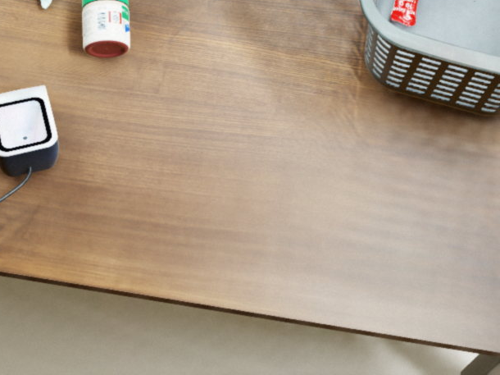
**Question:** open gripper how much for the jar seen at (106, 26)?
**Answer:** About 6 centimetres

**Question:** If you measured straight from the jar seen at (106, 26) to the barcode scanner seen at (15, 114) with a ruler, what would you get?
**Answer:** About 17 centimetres

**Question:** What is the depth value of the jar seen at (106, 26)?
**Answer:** About 210 centimetres

